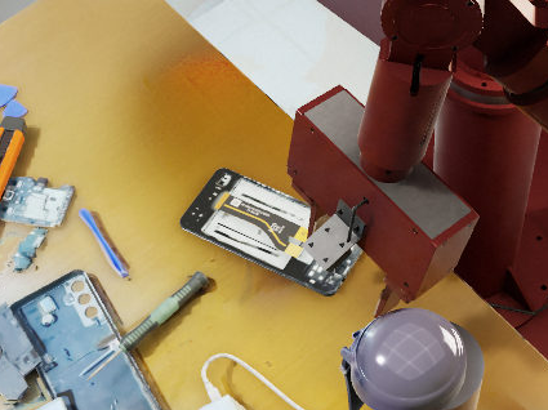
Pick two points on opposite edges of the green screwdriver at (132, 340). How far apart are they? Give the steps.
Physical size: about 13.2 cm
Endpoints: (88, 380), (204, 275)
Size in the image = sqrt((204 - 88)^2 + (380 - 275)^2) = 156 px
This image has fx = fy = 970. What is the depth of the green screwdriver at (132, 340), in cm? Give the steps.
Depth = focal length * physical size / size in the image = 970 * 13.2 / 156 = 82.1 cm
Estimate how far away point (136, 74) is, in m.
1.002
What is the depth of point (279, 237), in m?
0.874
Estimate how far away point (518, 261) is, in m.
1.492
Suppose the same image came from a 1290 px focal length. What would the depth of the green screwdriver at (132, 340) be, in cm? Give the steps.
Depth = focal length * physical size / size in the image = 1290 * 13.2 / 156 = 109.2 cm
